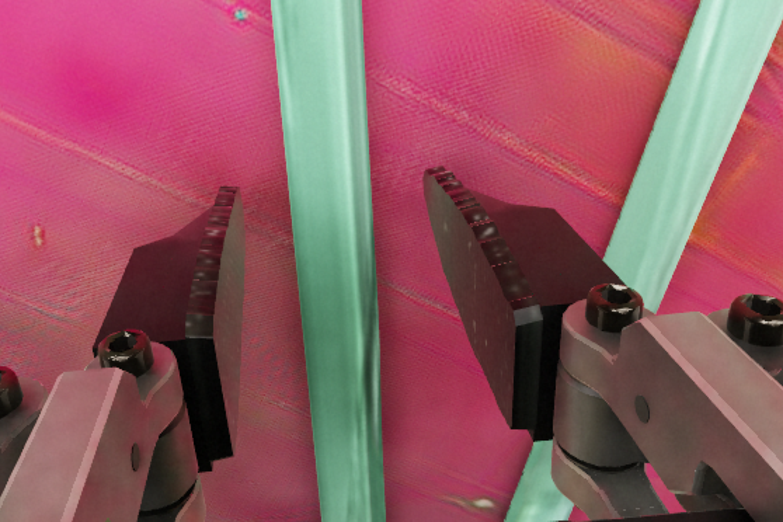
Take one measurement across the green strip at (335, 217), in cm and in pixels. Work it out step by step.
Real span ≈ 1.7 cm
Opposite edges: (291, 221), (373, 215)
Span in the image = √((373 − 291)² + (221 − 215)²) = 82 px
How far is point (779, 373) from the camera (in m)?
0.062
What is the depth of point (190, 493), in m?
0.078
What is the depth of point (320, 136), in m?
0.137
